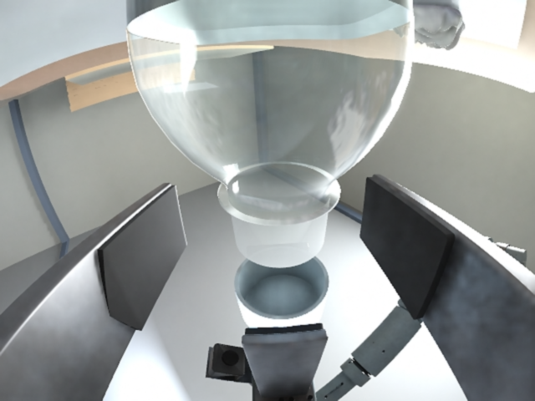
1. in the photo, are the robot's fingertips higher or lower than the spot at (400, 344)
higher
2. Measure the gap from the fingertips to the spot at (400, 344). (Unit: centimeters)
29.0 centimetres
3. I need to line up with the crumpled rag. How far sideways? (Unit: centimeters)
24.8 centimetres right
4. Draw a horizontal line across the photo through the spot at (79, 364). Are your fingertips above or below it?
above
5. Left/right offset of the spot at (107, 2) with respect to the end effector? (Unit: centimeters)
19.3 centimetres left
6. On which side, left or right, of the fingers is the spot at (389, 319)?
right
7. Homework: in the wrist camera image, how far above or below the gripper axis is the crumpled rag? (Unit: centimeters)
20.0 centimetres up
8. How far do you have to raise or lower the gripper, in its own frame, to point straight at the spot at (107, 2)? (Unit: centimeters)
20.4 centimetres up
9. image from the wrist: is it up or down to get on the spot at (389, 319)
down
